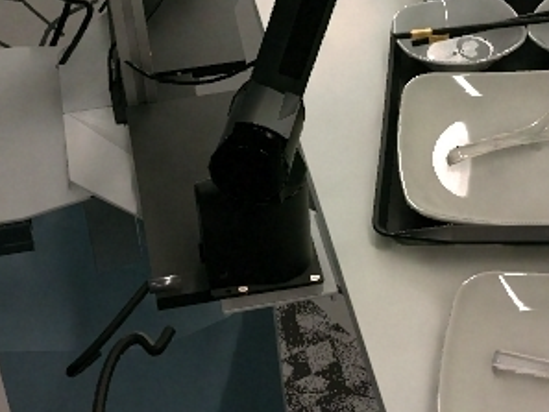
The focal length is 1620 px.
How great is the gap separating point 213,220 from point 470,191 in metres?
0.249

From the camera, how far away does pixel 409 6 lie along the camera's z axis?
1627 mm

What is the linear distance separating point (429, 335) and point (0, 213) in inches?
17.08

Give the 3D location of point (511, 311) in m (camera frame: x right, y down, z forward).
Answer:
(0.188, 0.084, 1.283)

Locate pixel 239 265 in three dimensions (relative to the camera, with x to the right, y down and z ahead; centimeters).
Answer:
(-2.9, 4.8, 132.4)

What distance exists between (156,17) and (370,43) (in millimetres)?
232

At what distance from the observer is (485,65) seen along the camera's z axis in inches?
61.45

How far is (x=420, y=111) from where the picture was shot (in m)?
1.504

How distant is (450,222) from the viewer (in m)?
1.353

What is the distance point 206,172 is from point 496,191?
0.869 ft

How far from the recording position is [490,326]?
1.272 metres

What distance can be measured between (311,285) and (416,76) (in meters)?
0.332

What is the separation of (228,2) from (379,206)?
1.346ft

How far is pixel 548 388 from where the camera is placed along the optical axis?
1214 millimetres

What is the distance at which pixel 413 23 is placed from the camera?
1.622 metres

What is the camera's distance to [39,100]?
163.4cm

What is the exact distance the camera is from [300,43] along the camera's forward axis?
1.210m

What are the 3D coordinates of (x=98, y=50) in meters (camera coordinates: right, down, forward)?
(-0.182, -0.161, 1.690)
